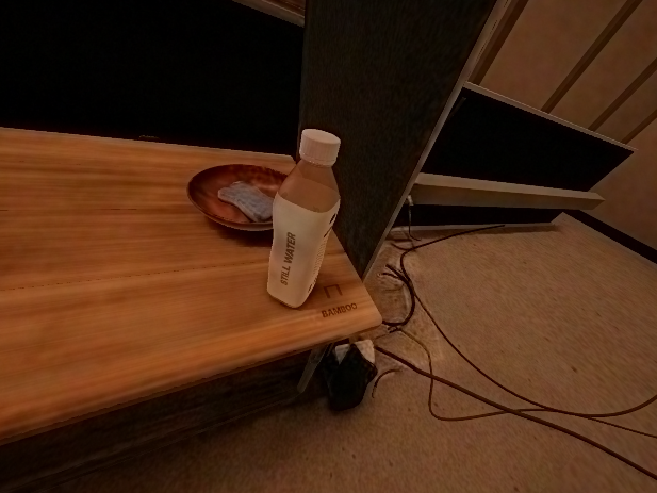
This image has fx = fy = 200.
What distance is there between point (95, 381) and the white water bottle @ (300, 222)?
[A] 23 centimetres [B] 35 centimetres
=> [A] 23 centimetres
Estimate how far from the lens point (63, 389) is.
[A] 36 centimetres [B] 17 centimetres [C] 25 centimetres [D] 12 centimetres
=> [B] 17 centimetres
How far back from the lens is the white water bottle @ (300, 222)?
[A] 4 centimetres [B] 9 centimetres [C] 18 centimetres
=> [C] 18 centimetres
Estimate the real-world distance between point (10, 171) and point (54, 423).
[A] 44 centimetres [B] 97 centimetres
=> [A] 44 centimetres
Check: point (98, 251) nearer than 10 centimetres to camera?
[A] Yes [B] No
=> [B] No
